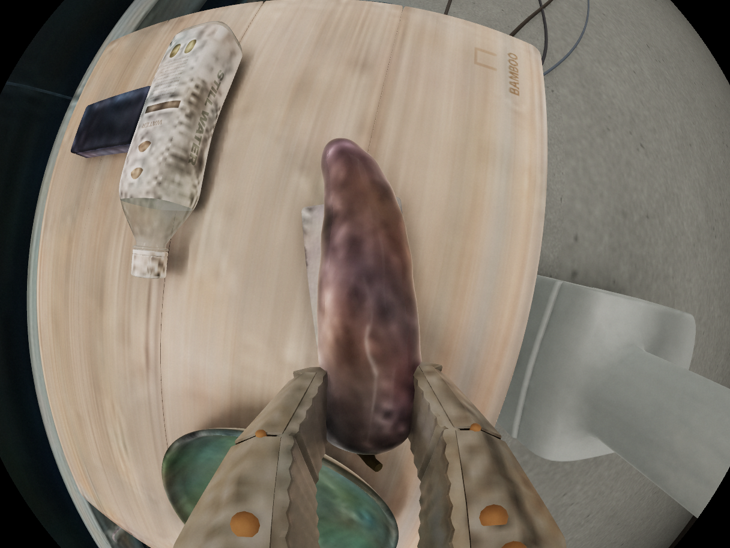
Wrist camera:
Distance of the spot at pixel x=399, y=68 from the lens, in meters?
0.191

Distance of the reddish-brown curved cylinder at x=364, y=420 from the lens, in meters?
0.090

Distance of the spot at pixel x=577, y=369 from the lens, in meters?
0.377

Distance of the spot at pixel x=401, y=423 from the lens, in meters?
0.092

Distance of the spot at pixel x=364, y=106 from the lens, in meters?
0.192

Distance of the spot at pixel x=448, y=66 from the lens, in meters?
0.190

